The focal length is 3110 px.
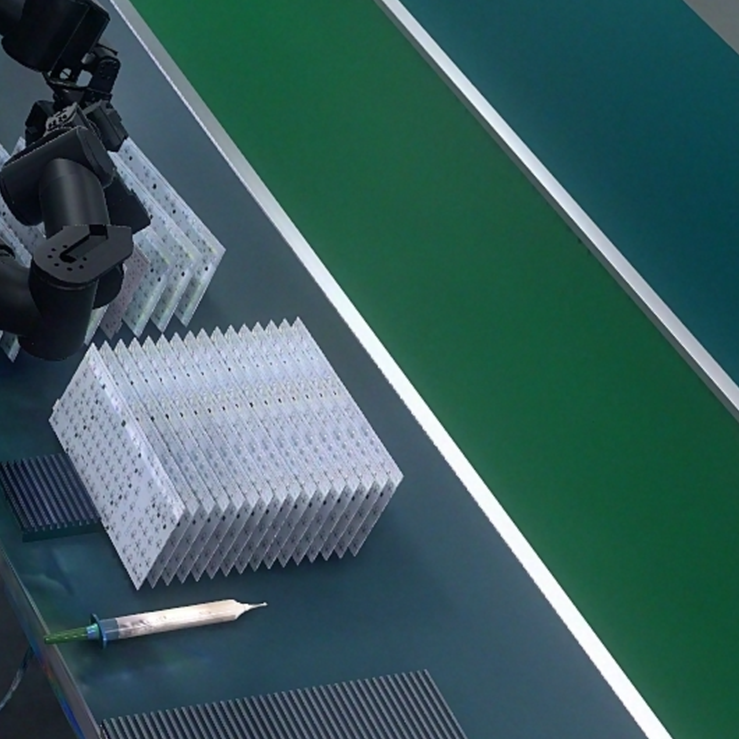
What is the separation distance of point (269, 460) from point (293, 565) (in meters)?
0.136

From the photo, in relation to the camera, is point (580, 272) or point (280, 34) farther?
point (280, 34)

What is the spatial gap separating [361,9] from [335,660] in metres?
1.766

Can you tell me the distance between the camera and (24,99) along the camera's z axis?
15.812 ft

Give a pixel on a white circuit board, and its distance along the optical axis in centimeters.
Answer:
(102,420), 396.0 centimeters

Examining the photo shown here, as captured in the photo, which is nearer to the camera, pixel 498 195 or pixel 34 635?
pixel 34 635

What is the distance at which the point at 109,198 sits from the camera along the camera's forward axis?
3.818 meters

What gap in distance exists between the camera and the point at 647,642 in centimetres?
386.4

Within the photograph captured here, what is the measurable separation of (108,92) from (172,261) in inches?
9.61

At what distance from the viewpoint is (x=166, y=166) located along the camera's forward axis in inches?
184.84

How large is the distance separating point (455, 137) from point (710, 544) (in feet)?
3.527

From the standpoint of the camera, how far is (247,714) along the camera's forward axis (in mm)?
3620

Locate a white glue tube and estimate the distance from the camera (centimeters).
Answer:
(158,625), 373.5 centimeters

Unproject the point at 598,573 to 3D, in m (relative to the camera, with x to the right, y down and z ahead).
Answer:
(0.293, 0.261, 3.972)

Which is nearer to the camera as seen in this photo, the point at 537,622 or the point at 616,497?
the point at 537,622

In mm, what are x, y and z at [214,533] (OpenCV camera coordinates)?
(-190, 201, 3813)

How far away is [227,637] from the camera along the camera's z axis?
12.337 ft

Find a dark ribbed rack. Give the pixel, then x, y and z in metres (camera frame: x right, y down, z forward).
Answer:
[28,498], at (-0.429, 0.162, 3.913)

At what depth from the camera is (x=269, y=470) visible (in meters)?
3.843

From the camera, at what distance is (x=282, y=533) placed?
3.850 metres
